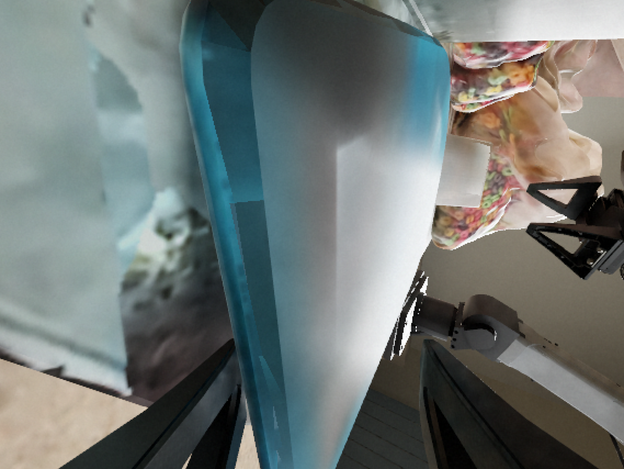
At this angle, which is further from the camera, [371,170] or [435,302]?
[435,302]

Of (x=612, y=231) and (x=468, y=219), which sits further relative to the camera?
(x=468, y=219)

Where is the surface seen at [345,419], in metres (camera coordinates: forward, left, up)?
(0.120, -0.013, -0.067)

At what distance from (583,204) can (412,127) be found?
1.495 ft

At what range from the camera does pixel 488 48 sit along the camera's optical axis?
0.357 metres

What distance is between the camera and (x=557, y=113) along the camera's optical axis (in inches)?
19.20

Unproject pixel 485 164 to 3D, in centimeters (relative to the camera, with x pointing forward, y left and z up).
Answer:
(36.9, -21.6, 8.9)

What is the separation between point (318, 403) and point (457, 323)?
18.33 inches

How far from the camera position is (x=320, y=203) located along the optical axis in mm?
60

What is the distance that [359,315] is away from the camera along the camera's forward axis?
10.4cm

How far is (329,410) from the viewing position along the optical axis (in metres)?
0.098

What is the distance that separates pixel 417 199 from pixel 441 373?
9.9cm

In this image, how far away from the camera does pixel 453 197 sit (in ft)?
1.316

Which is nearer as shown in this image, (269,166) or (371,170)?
(269,166)

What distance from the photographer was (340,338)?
0.301ft

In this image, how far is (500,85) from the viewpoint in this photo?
0.393 meters

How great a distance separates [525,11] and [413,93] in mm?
158
